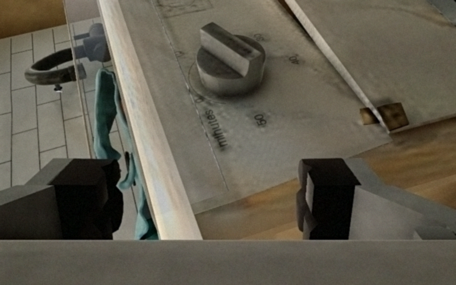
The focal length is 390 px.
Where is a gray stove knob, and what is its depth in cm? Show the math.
Location: (221, 65)
Opposite edges: (196, 55), (264, 66)
Apparent span = sqrt((264 - 196)**2 + (66 - 55)**2) = 69 px
True span ~ 3.9 cm
Distance from the camera = focal length * true span / apparent span = 390 * 3.9 / 69 = 22.0 cm
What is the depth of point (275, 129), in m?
0.205
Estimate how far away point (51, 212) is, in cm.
7.9
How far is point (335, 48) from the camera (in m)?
0.232
